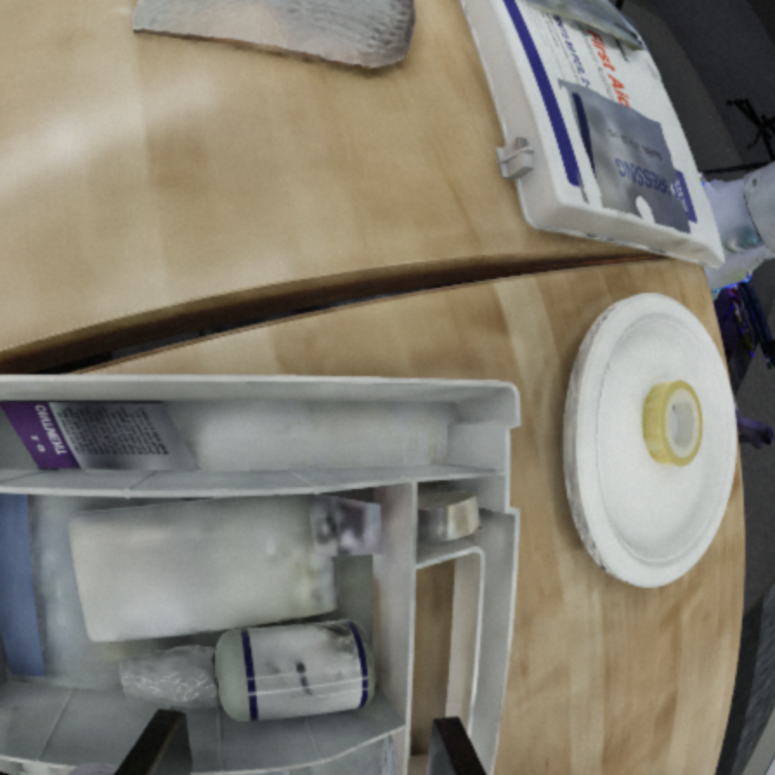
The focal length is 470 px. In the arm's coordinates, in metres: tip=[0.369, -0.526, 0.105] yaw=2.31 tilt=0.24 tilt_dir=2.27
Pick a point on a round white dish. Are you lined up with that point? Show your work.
Round white dish: pixel (604, 403)
Going straight down, the gripper lands at: (292, 691)
Offset right in the picture ≈ 0.155 m
Offset up in the picture ≈ 0.097 m
Picture right, in the arm's axes = (cos(yaw), sin(yaw)) = (cos(2.31), sin(2.31)) = (-0.674, 0.739)
Picture up, in the arm's axes = (-sin(yaw), cos(yaw)) = (-0.739, -0.674)
Move = offset right × picture right + offset up × picture up = 0.155 × (-0.674, 0.739) + 0.097 × (-0.739, -0.674) = (-0.176, 0.049) m
New position = tip + move = (0.369, -0.526) + (-0.176, 0.049) = (0.193, -0.477) m
Length of the move = √((-0.176)² + 0.049²) = 0.183 m
Lined up (within 0.02 m)? 0.183 ≥ 0.02, so no
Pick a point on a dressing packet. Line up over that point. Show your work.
Dressing packet: pixel (619, 129)
Going straight down, the gripper lands at: (292, 691)
Offset right in the picture ≈ 0.182 m
Offset up in the picture ≈ 0.251 m
Picture right, in the arm's axes = (cos(yaw), sin(yaw)) = (cos(2.31), sin(2.31)) = (-0.674, 0.739)
Picture up, in the arm's axes = (-sin(yaw), cos(yaw)) = (-0.739, -0.674)
Move = offset right × picture right + offset up × picture up = 0.182 × (-0.674, 0.739) + 0.251 × (-0.739, -0.674) = (-0.308, -0.035) m
New position = tip + move = (0.369, -0.526) + (-0.308, -0.035) = (0.061, -0.561) m
Length of the move = √((-0.308)² + (-0.035)²) = 0.310 m
Lined up already (within 0.02 m)? 0.310 ≥ 0.02, so no
